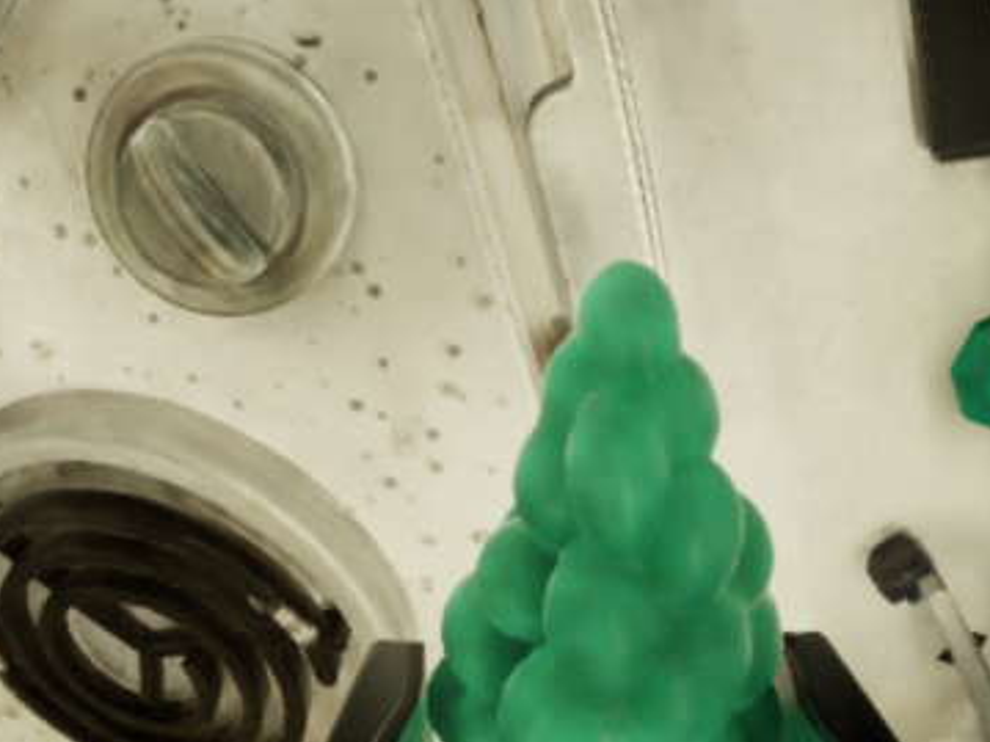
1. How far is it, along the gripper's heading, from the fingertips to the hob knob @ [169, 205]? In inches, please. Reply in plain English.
In the gripper's forward direction, the gap from the tips to the hob knob @ [169, 205] measures 1.5 inches.
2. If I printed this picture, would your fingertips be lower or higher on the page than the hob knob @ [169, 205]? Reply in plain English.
In the picture, the fingertips appear lower than the hob knob @ [169, 205].
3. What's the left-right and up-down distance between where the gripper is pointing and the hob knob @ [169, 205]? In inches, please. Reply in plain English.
Lining up the fingers on the hob knob @ [169, 205] means moving them 2.7 inches to the left and 2.5 inches up.
